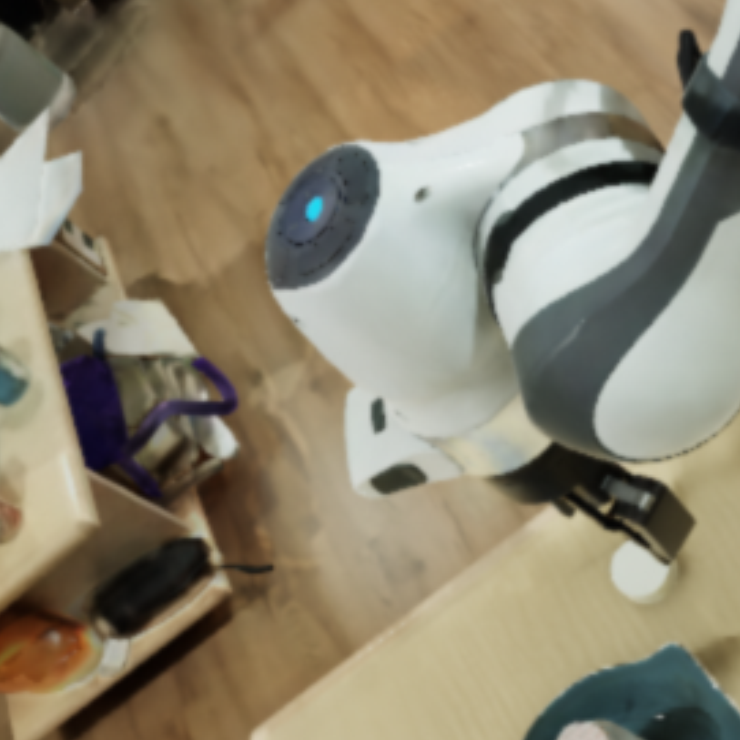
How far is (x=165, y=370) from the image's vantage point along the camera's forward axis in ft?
7.255

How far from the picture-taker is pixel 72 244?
96.65 inches

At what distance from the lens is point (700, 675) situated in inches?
27.28

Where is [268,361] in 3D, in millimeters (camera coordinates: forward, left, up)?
(2289, 205, 15)

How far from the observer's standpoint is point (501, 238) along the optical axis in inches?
18.07

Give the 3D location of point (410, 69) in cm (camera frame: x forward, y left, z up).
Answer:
(247.5, -9.1, 65.6)

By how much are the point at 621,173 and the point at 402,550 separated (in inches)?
58.75

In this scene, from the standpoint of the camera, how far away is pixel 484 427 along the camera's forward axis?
539 mm

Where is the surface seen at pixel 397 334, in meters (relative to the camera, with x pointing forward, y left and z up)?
(0.481, -0.012, 0.015)

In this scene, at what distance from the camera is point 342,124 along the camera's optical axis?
251.9 centimetres

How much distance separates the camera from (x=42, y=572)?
1.698 metres

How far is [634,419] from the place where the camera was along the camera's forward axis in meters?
0.416

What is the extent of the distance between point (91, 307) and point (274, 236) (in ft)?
6.845

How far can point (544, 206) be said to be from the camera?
0.444 m
